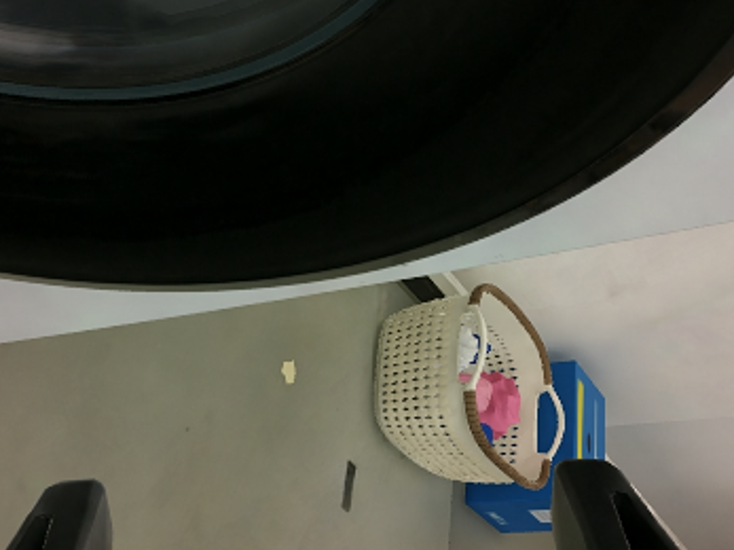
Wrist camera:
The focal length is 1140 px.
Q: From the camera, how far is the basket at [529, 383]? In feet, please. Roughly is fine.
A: 6 feet
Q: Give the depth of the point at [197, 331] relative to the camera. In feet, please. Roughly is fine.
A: 4 feet
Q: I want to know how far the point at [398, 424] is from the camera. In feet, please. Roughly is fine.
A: 5 feet
